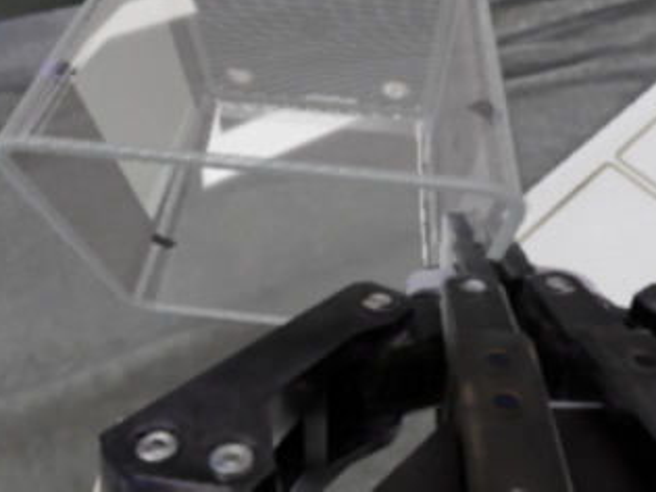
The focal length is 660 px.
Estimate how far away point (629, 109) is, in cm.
32.0
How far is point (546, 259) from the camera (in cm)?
27.0
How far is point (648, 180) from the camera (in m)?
0.295
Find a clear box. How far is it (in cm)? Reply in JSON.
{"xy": [250, 194], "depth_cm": 21.7}
